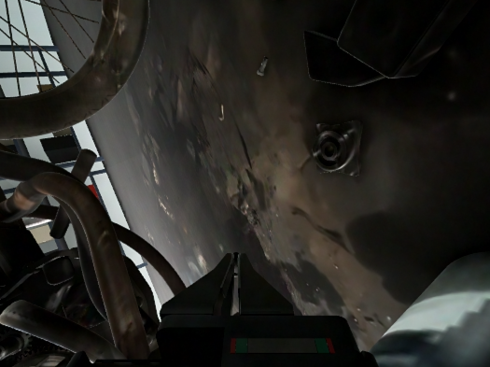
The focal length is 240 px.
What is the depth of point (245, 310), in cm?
9.1
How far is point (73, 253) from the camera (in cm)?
28.3
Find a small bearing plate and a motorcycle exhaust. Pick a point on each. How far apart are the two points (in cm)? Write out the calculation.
Small bearing plate: pixel (322, 154), depth: about 25.8 cm
Motorcycle exhaust: pixel (21, 202), depth: about 27.1 cm
Difference across the image: about 33.9 cm
Depth difference = 27.1 - 25.8 = 1.3 cm
Distance = sqrt(difference across the image^2 + depth difference^2) = sqrt(33.9^2 + 1.3^2) = 33.9 cm
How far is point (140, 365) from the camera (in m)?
0.08
